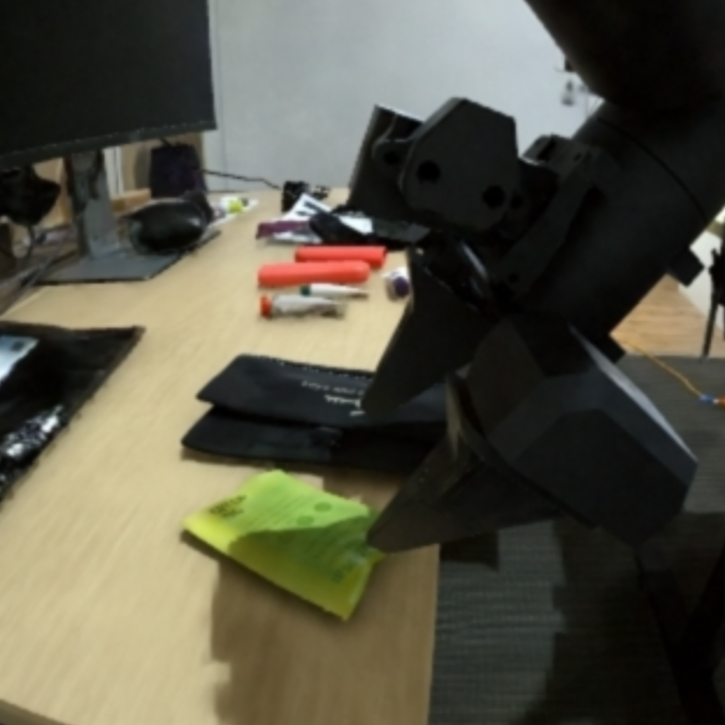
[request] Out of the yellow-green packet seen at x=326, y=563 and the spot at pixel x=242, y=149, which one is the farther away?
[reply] That would be the spot at pixel x=242, y=149.
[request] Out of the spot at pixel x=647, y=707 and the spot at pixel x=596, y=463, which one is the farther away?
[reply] That would be the spot at pixel x=647, y=707.
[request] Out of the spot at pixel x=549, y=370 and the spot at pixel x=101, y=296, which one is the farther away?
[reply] That would be the spot at pixel x=101, y=296.
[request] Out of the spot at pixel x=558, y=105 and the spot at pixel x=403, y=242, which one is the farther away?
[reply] That would be the spot at pixel x=558, y=105.
